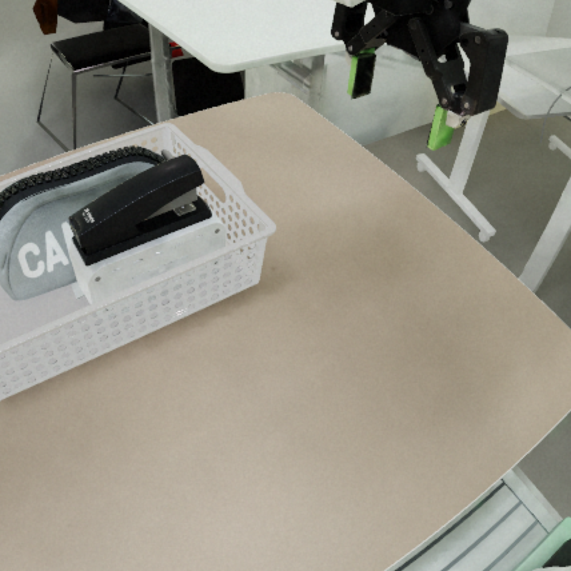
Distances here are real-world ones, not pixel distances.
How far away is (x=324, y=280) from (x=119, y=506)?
28.5cm

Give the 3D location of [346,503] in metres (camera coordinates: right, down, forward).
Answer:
(0.048, 0.163, 0.364)

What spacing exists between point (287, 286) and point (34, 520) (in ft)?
1.019

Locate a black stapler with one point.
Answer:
[115,224]

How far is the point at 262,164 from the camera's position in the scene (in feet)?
2.072

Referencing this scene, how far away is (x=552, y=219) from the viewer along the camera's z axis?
55.72 inches

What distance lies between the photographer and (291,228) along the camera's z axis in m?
0.557

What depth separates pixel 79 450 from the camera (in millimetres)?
370

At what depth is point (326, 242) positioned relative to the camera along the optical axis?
0.547 meters

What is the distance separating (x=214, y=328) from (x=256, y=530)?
186 millimetres

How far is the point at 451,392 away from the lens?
43.5 centimetres

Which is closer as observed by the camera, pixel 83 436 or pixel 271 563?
pixel 271 563

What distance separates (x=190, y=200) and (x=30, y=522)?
0.963 ft

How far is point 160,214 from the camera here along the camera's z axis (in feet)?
1.388

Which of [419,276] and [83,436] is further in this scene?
[419,276]

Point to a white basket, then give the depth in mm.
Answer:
[51, 346], 376 mm

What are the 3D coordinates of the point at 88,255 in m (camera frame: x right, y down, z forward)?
(-0.157, -0.024, 0.393)

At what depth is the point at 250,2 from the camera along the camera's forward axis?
1.091 meters

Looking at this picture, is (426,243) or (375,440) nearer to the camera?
(375,440)
